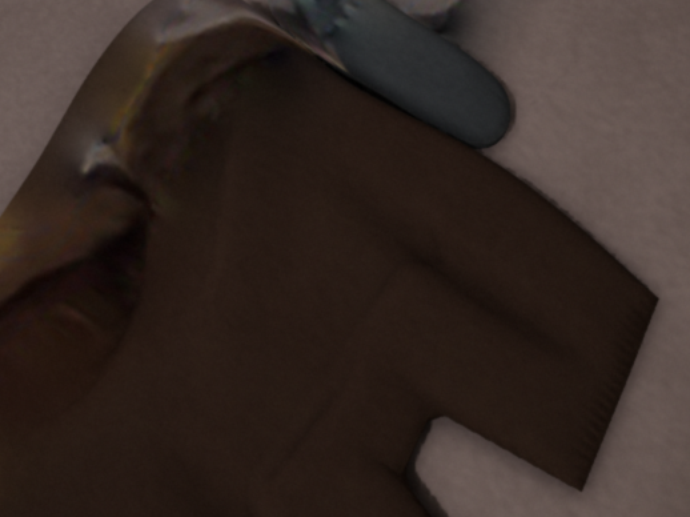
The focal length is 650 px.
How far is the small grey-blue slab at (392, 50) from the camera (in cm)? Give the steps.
Actual size ≈ 4.9 cm
Edges: (369, 87), (413, 18)
Apparent size = √((413 - 369)² + (87 - 18)²) = 82 px
Distance from the camera = focal length · actual size / apparent size = 650 · 4.9 / 82 = 38.8 cm
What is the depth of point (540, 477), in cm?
34.6
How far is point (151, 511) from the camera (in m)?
0.316
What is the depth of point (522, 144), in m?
0.385
